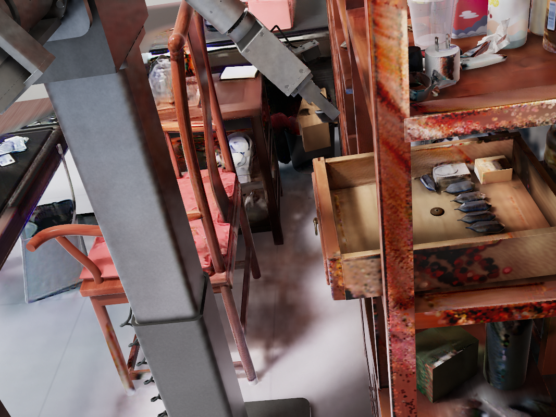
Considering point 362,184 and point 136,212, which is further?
point 136,212

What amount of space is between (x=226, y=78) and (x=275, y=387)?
1229 mm

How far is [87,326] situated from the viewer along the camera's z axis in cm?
241.2

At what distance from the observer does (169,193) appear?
47.18 inches

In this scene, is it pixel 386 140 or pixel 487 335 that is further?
pixel 487 335

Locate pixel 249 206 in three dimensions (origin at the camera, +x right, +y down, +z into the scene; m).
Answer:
(-0.122, -0.010, 2.612)

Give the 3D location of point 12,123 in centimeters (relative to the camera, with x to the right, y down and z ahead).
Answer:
(-95.0, -30.3, 218.3)

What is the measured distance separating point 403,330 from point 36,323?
2.07 metres

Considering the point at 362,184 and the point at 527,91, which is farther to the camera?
the point at 362,184

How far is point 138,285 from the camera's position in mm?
1266

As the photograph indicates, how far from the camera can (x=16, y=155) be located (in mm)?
1938

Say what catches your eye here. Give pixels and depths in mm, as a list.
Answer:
- crumpled clear wrapper [480, 51]: 647 mm
- white plug charger [439, 57]: 631 mm
- cream box [495, 172]: 897 mm

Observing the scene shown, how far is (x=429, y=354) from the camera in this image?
118.5cm

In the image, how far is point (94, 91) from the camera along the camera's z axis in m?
1.01

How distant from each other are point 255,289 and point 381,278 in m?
1.71

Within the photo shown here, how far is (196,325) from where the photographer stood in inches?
52.02

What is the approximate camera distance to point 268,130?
8.665 ft

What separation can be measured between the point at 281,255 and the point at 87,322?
2.707ft
